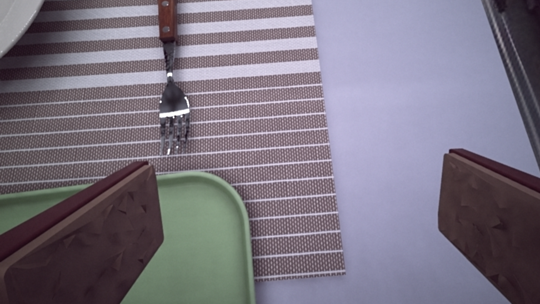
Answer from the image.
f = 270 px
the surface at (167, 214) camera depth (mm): 193
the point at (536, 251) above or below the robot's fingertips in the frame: below
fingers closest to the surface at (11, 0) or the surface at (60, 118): surface at (60, 118)
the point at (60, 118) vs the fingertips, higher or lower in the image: higher
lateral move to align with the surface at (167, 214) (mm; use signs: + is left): 87
